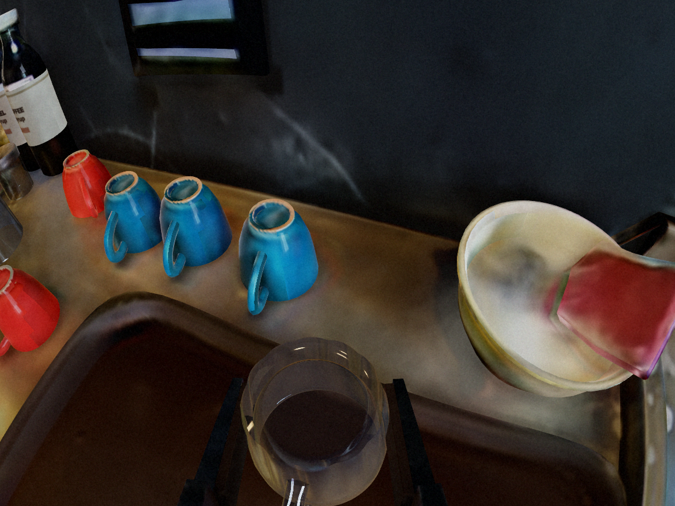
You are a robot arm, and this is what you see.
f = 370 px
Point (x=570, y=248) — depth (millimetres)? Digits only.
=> 258
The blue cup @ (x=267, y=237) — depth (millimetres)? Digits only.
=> 244
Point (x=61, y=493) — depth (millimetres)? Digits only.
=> 157
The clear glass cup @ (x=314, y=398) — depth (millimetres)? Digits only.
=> 95
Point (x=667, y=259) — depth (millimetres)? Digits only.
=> 227
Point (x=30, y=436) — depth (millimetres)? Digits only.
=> 171
